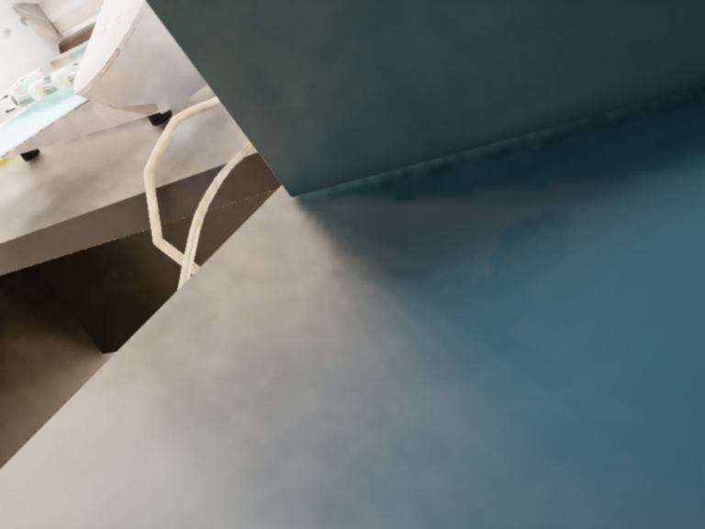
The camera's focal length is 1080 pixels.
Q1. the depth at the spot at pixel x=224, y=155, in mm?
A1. 467

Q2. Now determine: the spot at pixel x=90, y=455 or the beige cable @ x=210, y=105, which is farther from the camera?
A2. beige cable @ x=210, y=105

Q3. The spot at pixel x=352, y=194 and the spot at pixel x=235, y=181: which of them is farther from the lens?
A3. spot at pixel x=235, y=181

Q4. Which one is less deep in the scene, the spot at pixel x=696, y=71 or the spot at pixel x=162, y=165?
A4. spot at pixel x=696, y=71

